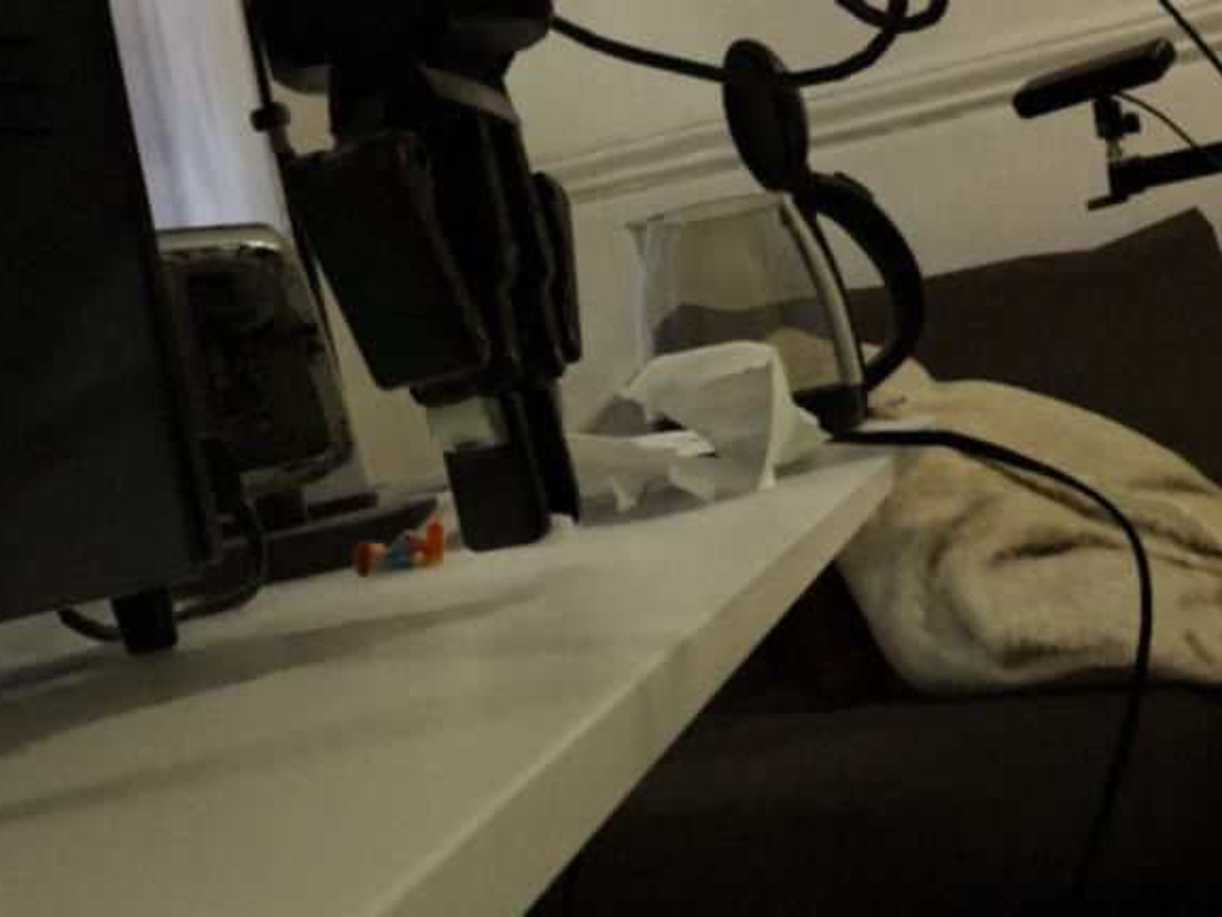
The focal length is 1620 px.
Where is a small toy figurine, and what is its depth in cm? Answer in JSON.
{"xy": [397, 552], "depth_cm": 60.0}
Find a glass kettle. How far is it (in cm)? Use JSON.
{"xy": [684, 291], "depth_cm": 110.4}
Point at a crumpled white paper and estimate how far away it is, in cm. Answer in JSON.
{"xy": [749, 376], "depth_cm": 68.2}
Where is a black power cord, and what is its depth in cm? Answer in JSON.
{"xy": [238, 595], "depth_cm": 56.1}
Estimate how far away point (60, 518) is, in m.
0.44
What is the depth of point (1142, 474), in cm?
180.2
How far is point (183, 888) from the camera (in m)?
0.17
